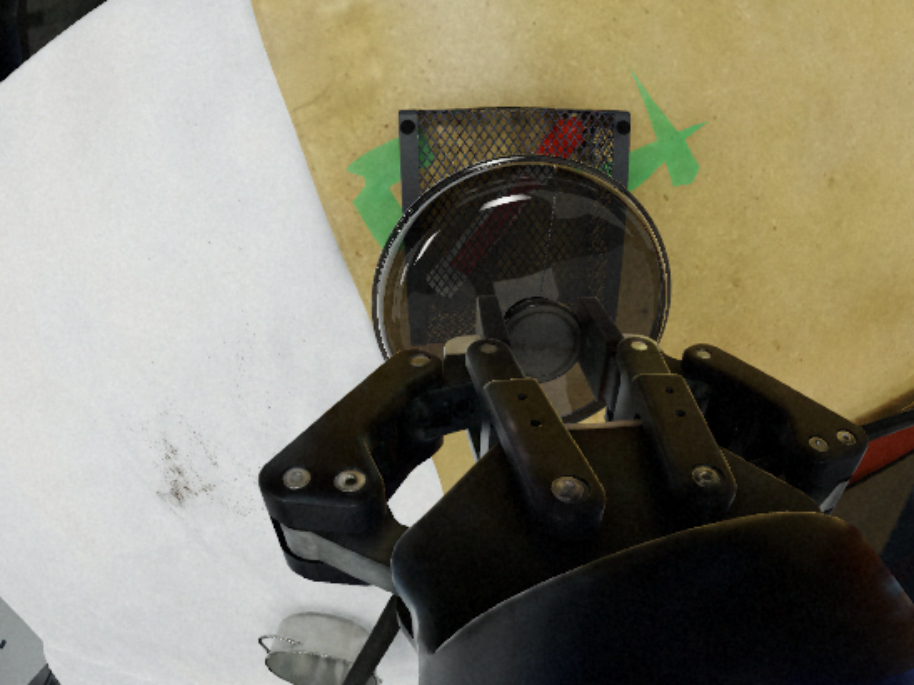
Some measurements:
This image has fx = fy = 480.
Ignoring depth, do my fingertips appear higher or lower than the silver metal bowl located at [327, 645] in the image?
Higher
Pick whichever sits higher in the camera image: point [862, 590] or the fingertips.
The fingertips
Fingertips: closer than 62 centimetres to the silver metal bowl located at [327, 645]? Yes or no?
Yes
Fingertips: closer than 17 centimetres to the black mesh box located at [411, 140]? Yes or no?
Yes
